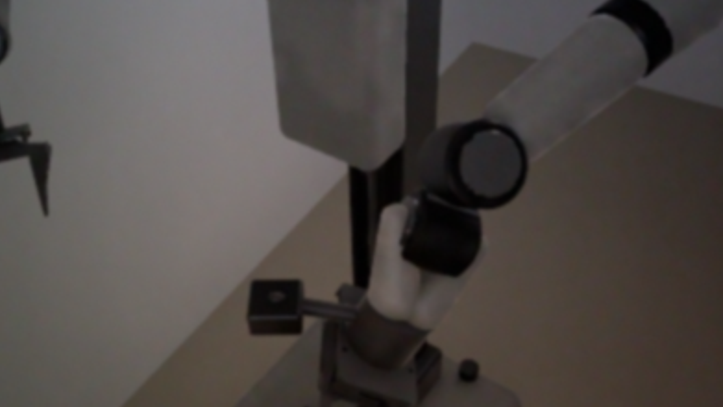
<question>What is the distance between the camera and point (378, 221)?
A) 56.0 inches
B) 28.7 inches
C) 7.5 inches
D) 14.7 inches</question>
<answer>A</answer>
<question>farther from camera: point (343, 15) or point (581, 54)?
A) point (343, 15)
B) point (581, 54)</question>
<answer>A</answer>
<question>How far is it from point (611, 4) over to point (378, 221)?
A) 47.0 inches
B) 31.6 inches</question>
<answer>B</answer>
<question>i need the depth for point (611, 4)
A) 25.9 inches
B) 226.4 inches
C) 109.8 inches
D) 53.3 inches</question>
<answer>A</answer>
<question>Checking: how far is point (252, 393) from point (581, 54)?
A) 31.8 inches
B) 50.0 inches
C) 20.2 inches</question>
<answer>B</answer>
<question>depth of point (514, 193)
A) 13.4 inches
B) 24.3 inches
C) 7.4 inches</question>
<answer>B</answer>
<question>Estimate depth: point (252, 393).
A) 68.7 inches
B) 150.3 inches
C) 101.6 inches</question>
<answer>A</answer>
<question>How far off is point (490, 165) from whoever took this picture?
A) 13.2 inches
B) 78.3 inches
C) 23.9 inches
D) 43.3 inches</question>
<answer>C</answer>
